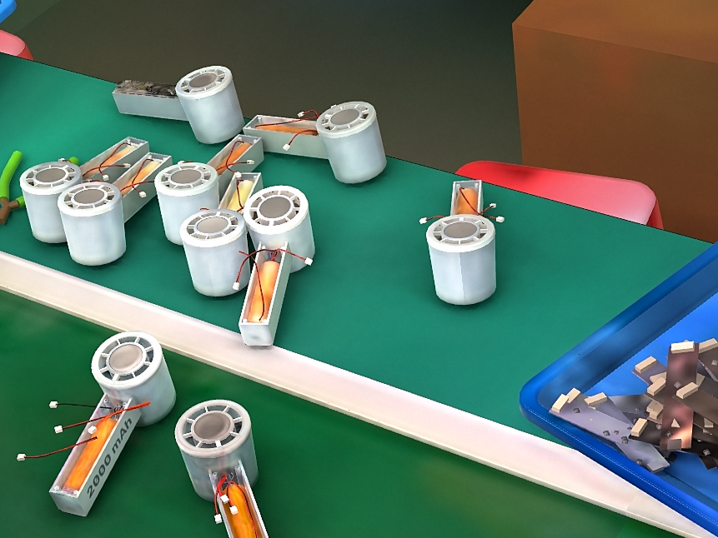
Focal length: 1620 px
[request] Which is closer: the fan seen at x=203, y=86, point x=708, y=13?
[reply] That's the fan seen at x=203, y=86.
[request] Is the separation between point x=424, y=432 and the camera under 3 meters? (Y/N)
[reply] Y
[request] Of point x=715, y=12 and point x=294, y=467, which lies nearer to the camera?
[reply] Point x=294, y=467 is closer to the camera.
